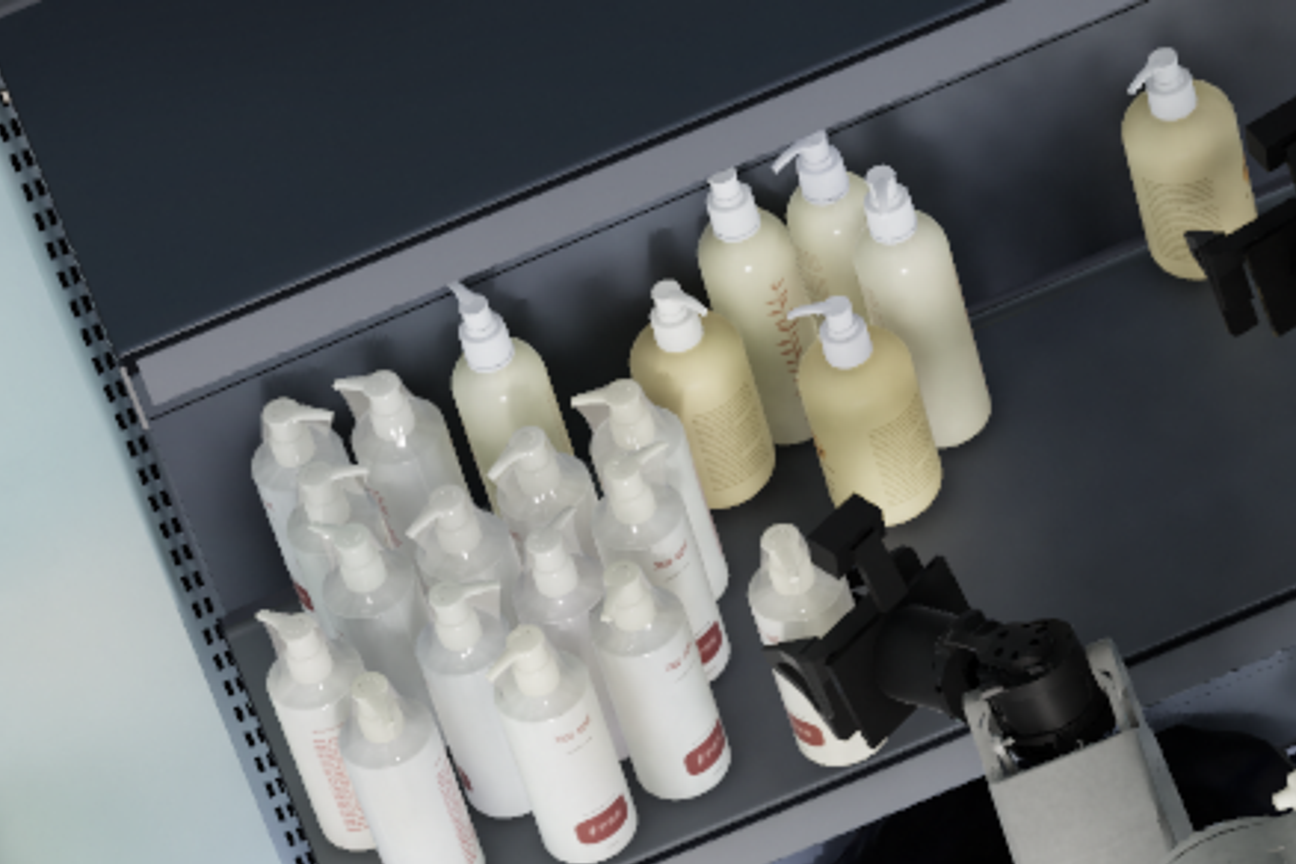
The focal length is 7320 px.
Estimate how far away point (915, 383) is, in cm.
450.7
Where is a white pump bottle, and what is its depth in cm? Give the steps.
Pixel: (572, 767)
Endpoints: (515, 759), (606, 727)
Span in the image = sqrt((606 - 515)^2 + (759 - 727)^2) = 96 px
Actual span ≈ 5.8 cm
Depth = focal length * actual span / span in the image = 7320 * 5.8 / 96 = 442.2 cm
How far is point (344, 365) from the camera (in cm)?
453.8
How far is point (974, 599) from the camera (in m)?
4.51
